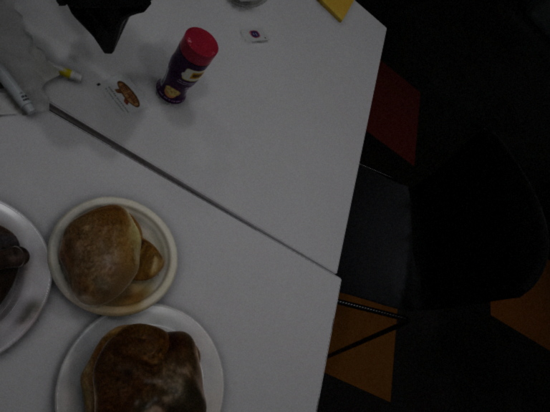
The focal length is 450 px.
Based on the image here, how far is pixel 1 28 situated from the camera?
562mm

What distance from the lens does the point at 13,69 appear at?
56.6 cm

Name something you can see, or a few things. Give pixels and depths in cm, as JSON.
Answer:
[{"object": "golden bread roll", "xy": [89, 250], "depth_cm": 47.1}, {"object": "condiment packet", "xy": [114, 90], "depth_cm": 64.2}, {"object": "white yellow tube", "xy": [68, 71], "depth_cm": 60.2}, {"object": "purple bottle", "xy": [177, 79], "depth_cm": 64.2}]

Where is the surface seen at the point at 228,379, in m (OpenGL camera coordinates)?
(-0.059, -0.219, -0.568)

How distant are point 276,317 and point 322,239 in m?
0.171

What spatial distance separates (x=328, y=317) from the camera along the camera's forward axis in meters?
0.696

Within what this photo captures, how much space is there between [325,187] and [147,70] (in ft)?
1.167

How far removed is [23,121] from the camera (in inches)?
21.86

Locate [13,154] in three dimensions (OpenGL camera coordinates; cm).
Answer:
(-31.0, 6.2, -53.3)

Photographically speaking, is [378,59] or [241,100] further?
[378,59]

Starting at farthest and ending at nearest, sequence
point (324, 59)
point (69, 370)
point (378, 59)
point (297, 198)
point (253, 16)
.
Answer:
point (378, 59) → point (324, 59) → point (253, 16) → point (297, 198) → point (69, 370)

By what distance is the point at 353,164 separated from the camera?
87.9 cm

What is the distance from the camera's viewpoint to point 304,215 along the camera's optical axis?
0.752 metres

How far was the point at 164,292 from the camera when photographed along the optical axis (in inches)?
21.64

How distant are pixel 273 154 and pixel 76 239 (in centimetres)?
38.1

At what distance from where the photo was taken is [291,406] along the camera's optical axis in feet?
1.975

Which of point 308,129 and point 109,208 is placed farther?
point 308,129

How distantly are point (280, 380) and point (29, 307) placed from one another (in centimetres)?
32.5
